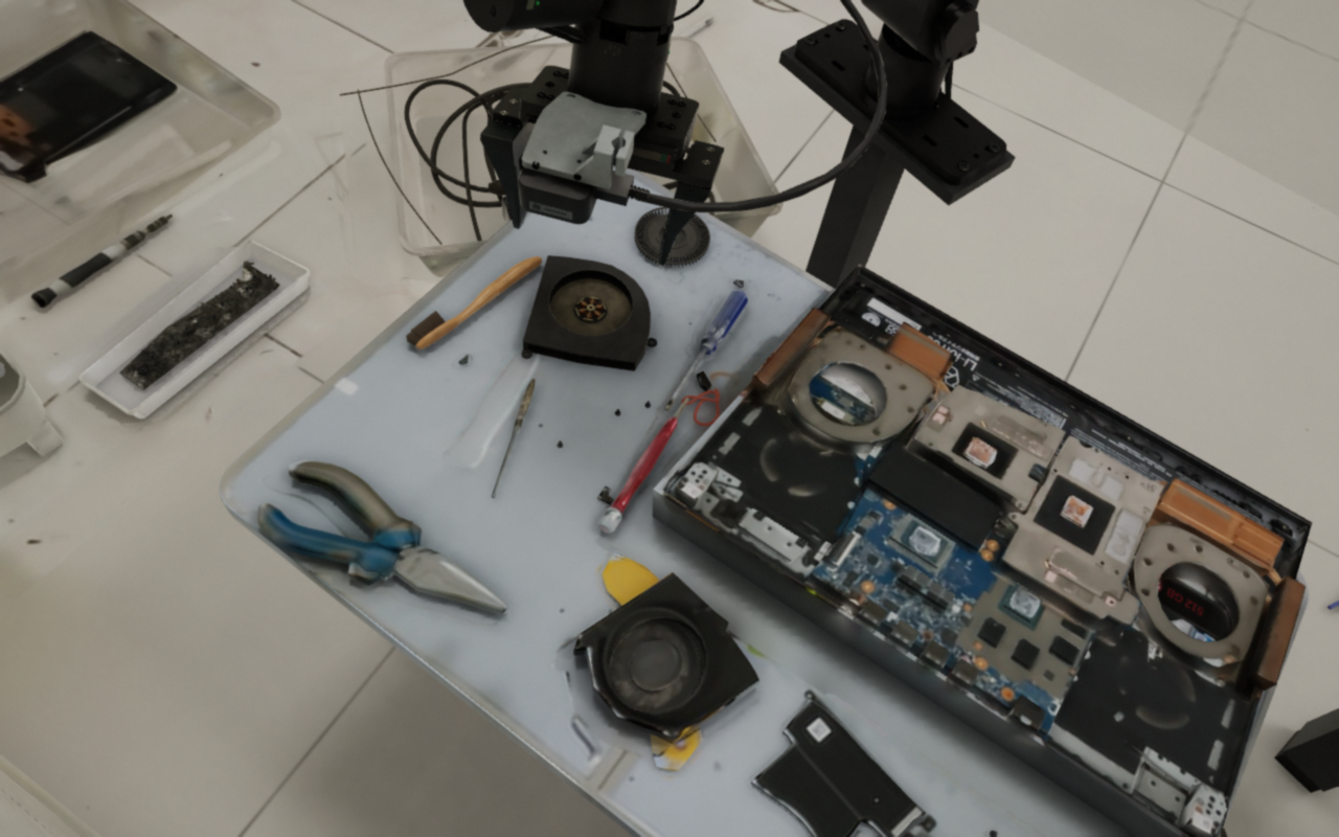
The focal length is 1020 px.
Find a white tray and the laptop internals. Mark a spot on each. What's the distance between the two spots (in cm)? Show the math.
White tray: pixel (294, 273), depth ~ 105.9 cm
Laptop internals: pixel (1105, 511), depth ~ 65.6 cm
Gap across the image ~ 70.3 cm
Depth gap = 105.9 - 65.6 = 40.3 cm
Straight-line distance = sqrt(gap across the image**2 + depth gap**2) = sqrt(70.3**2 + 40.3**2) = 81.0 cm
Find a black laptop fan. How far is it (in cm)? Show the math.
Position in the image: (574, 320)
Edges: (533, 306), (650, 319)
Size in pixels = sqrt((650 - 533)**2 + (319 - 306)**2) = 118 px
Physical size ~ 8.5 cm
Depth = focal length * physical size / size in pixels = 1020 * 8.5 / 118 = 73.5 cm
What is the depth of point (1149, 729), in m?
0.59
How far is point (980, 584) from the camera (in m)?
0.63
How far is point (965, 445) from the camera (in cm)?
67.1
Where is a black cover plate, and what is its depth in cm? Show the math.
Position in the image: (839, 769)
Edges: (805, 827), (868, 755)
Size in pixels = sqrt((868 - 805)**2 + (827 - 755)**2) = 96 px
Physical size ~ 5.6 cm
Depth = focal length * physical size / size in pixels = 1020 * 5.6 / 96 = 59.5 cm
